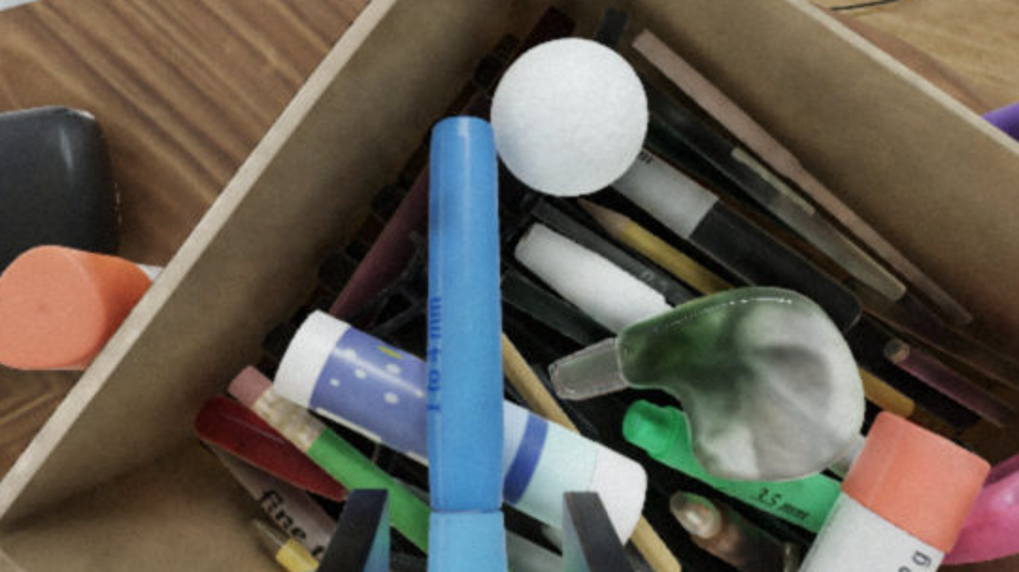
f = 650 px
Q1. How wide must the gripper open to fit around the white golf ball at x=550, y=114?
A1. The white golf ball at x=550, y=114: about 4.1 cm.

Q2. Next, the distance between the blue glue stick at x=342, y=357 and the white golf ball at x=550, y=114.
A2. ~7.8 cm

